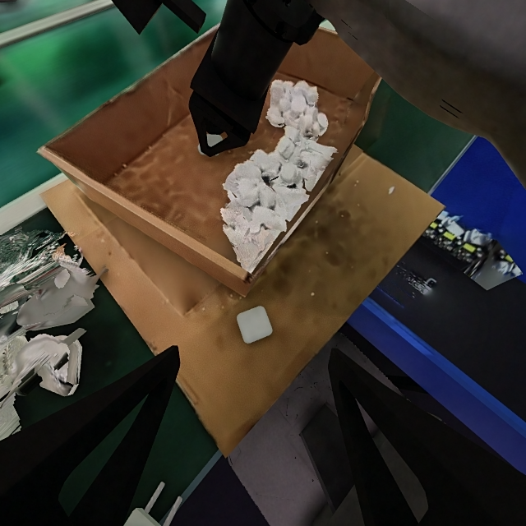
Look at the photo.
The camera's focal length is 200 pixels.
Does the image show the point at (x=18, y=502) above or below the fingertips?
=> Below.
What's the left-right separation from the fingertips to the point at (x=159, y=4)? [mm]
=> left: 82
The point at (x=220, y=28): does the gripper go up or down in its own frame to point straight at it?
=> up
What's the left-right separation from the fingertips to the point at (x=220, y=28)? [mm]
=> left: 32
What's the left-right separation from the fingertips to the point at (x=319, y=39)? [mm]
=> right: 85
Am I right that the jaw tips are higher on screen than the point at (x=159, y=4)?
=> No.
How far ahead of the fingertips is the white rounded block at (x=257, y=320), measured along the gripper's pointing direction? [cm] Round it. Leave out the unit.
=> 8
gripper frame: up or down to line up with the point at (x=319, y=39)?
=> up
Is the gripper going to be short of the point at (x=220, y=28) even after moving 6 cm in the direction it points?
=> Yes.
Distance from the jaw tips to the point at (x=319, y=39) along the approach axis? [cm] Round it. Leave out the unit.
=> 32
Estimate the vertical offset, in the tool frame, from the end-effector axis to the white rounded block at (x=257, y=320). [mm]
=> down: 37
